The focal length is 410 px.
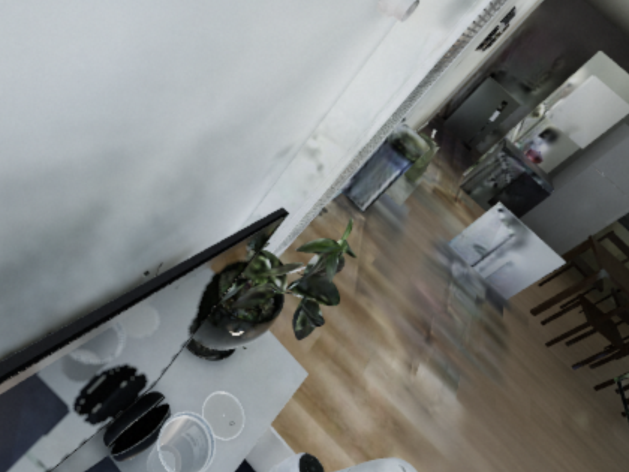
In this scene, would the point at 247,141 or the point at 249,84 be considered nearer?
the point at 249,84

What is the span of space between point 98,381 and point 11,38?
1.199 ft

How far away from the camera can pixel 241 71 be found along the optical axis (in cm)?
69.7

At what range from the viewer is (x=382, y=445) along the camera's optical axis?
204.3 cm

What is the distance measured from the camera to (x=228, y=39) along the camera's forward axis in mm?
595

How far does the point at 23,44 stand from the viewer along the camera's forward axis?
348 millimetres

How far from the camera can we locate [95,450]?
783 millimetres

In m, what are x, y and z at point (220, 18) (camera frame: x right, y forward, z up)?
(-0.128, 0.544, 0.292)

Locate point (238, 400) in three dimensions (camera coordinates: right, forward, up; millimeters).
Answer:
(-197, 1041, -420)

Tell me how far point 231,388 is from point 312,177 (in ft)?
2.481

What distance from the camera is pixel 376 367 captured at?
2377 mm

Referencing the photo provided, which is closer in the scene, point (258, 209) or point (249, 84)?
point (249, 84)

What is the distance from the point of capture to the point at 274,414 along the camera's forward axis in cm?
108.0

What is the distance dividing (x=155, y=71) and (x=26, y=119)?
17.0 centimetres

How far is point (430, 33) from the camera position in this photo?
1.155 meters

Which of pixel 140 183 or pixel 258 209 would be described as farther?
pixel 258 209

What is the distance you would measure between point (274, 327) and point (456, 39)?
150.7cm
